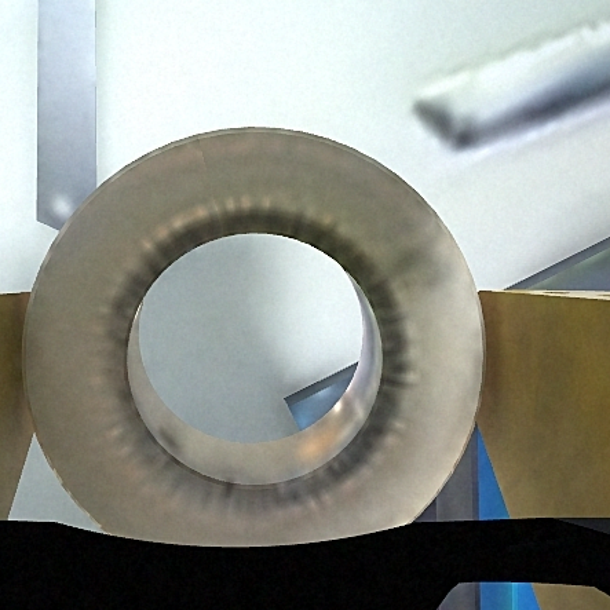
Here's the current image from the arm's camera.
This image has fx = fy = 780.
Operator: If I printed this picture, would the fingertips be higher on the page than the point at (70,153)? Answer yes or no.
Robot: no
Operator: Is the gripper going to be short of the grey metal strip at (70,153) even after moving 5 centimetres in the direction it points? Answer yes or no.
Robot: yes
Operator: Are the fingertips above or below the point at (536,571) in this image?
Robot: above
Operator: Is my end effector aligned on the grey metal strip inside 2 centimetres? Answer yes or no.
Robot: no
